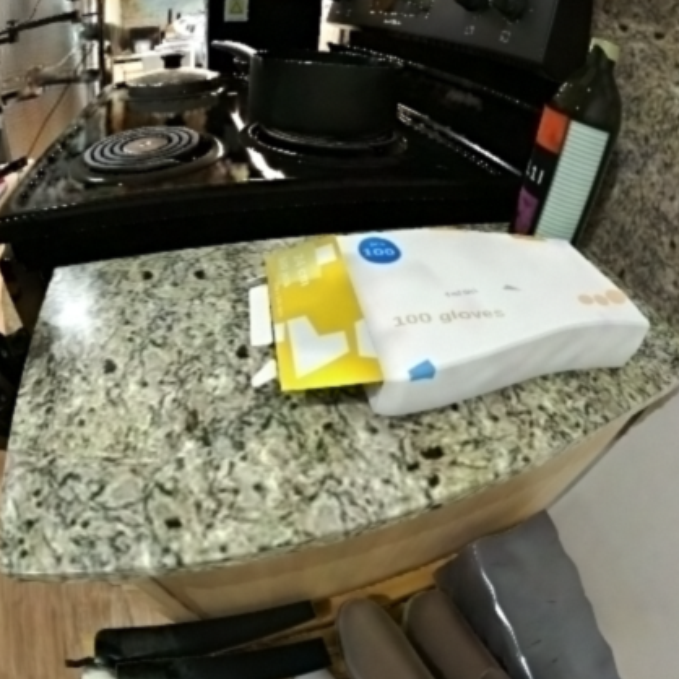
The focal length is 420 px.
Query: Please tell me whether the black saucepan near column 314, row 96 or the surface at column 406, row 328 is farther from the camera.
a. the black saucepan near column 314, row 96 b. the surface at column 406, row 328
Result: a
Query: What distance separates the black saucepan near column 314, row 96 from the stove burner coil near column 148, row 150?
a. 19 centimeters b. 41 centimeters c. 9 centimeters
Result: a
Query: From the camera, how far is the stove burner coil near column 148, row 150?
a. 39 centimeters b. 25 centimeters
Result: a
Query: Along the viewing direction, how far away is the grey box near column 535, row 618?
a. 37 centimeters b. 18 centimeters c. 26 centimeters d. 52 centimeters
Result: a
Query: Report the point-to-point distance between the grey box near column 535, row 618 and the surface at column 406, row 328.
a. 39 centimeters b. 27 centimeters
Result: a
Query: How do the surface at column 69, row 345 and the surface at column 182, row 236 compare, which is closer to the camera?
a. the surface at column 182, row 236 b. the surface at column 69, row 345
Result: b
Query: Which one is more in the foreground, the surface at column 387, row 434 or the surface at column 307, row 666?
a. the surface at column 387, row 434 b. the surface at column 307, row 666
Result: a
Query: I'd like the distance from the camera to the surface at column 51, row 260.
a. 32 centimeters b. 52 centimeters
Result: a
